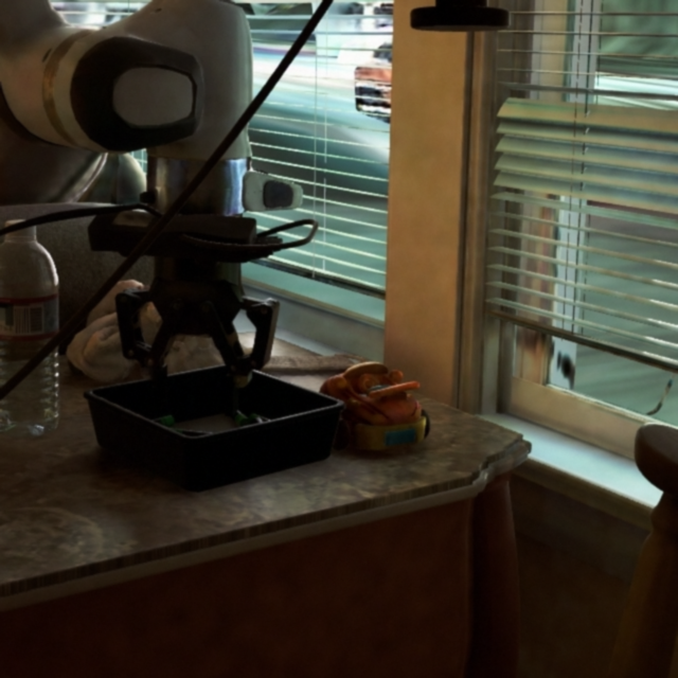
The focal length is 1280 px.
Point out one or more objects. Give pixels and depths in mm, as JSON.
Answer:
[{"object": "orange toy car", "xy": [402, 422], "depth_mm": 1142}, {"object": "window blind", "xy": [548, 136], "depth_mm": 1274}]

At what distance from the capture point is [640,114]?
3.888 feet

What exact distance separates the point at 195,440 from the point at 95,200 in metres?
0.708

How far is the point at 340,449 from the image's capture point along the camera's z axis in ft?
3.773

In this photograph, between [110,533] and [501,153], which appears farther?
[501,153]

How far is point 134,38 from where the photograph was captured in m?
0.976

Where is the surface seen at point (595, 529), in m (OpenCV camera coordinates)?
(0.256, 0.189, 1.275)

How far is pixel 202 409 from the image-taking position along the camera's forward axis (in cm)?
121.7

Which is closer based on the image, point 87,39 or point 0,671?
point 0,671

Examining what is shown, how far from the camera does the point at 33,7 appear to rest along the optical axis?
1.035 metres

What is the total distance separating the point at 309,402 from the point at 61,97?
0.354m

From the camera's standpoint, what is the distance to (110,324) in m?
1.364

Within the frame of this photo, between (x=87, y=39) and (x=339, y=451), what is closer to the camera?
(x=87, y=39)

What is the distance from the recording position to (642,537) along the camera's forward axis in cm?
122.5

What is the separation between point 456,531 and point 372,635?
117 millimetres

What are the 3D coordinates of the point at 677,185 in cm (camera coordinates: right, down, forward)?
(30.5, -13.8, 115.5)

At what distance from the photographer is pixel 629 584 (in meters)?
1.248

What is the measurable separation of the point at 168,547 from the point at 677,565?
1.234ft
